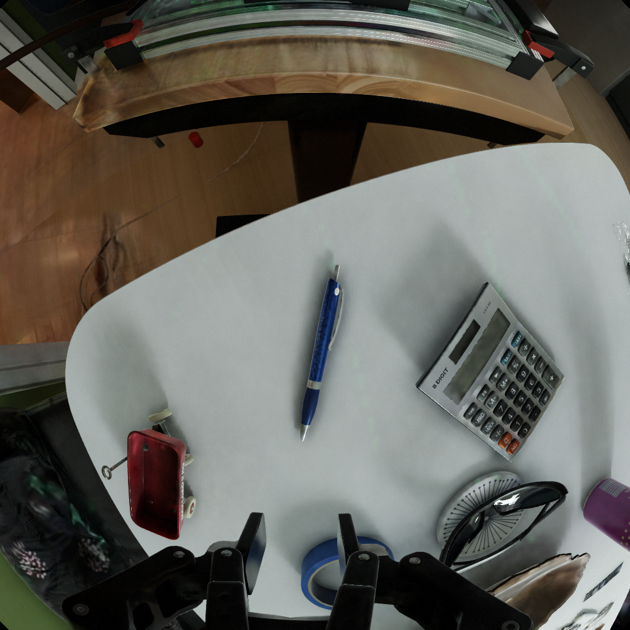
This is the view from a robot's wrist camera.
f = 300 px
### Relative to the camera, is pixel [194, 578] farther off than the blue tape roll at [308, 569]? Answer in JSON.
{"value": false}

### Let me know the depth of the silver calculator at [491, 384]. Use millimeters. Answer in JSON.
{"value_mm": 216}

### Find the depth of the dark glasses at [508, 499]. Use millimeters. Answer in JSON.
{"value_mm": 215}

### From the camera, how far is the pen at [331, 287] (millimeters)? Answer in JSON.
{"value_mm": 224}

